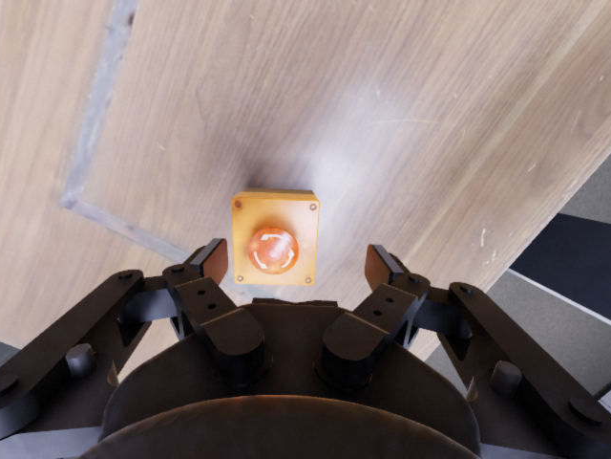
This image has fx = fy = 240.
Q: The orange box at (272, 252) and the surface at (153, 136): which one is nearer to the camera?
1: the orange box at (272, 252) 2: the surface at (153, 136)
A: 1
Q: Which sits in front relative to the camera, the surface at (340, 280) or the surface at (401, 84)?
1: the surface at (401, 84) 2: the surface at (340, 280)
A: 1
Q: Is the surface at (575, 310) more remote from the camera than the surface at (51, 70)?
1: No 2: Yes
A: 2
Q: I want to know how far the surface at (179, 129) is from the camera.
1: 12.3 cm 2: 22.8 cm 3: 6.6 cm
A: 2
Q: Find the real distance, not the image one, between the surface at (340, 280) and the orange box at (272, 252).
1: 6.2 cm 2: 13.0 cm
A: 2
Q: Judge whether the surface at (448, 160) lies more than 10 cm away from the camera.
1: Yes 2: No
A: 1
